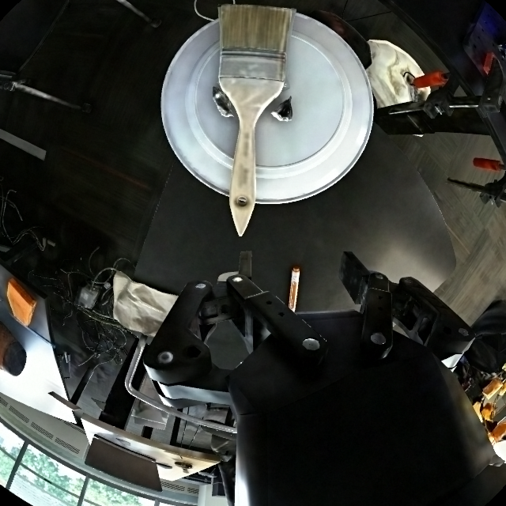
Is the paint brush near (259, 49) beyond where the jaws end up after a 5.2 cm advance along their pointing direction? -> No
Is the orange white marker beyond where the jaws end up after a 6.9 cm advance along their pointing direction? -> Yes
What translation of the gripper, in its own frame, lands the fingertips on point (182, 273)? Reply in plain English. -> The TCP reaches point (182, 273) after a tool-frame translation of 13.3 cm to the left, 8.9 cm down and 13.9 cm forward.
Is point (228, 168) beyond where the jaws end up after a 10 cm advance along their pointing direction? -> No
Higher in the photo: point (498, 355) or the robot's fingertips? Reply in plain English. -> The robot's fingertips are higher in the photo.
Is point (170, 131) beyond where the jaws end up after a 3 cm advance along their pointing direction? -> Yes
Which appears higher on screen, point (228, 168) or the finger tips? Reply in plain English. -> Point (228, 168) is higher in the camera image.
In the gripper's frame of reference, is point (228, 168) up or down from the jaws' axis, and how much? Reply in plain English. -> The up/down offset of point (228, 168) from the tool axis, in the gripper's own frame, is 6.2 cm up.
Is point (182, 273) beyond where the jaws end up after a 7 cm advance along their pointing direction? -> Yes
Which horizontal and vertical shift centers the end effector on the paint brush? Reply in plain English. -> I'd say 2.6 cm to the left and 16.1 cm up.
